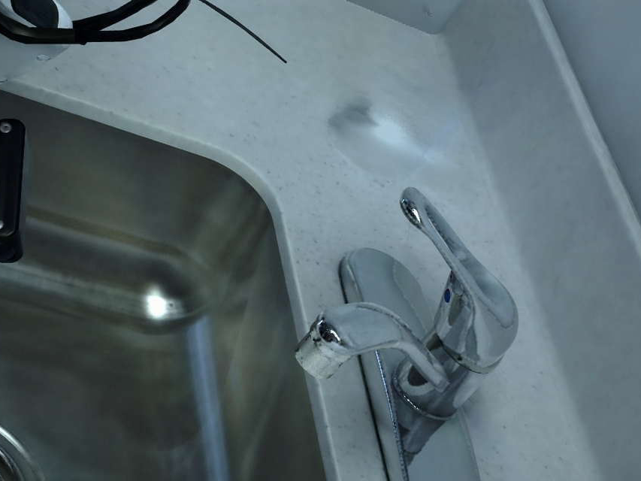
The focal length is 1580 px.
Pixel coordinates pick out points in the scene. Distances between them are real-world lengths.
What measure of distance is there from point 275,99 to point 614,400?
31.6cm

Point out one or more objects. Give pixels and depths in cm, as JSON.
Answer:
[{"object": "chrome faucet spout", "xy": [455, 382], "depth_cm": 89.8}, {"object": "chrome faucet lever handle", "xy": [483, 336], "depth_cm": 87.2}]

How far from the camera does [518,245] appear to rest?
113.4 centimetres

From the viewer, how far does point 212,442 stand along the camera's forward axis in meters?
1.023

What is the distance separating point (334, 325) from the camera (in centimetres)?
70.4

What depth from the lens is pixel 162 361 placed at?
1.081m

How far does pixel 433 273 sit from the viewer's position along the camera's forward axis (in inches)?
41.74

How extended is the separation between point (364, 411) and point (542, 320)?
0.699 ft

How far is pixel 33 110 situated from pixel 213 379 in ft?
0.707

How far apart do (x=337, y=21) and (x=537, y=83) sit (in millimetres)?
174

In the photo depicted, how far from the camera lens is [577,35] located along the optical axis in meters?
1.165

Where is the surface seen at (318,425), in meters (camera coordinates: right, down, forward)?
(-0.001, 0.106, 0.899)

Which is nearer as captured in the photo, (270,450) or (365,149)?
(270,450)

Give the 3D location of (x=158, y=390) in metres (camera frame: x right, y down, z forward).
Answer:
(-0.109, 0.101, 1.061)

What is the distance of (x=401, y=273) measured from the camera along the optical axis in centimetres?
101.8

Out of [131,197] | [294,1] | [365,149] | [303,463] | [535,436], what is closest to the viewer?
[303,463]

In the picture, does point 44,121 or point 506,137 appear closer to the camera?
point 44,121

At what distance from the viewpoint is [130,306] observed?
1100 mm
